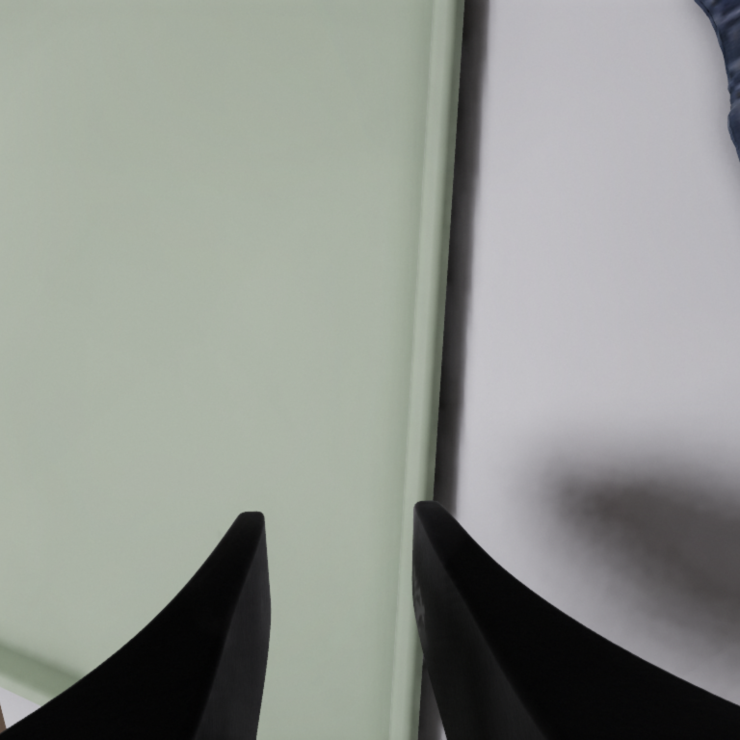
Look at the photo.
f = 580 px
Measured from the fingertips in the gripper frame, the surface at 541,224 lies 6.6 cm right, 5.5 cm up and 8.6 cm forward.
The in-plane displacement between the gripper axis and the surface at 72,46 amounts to 11.1 cm left and 12.3 cm up.
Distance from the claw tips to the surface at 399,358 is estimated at 9.6 cm.
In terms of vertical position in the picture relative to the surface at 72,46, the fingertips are further down.
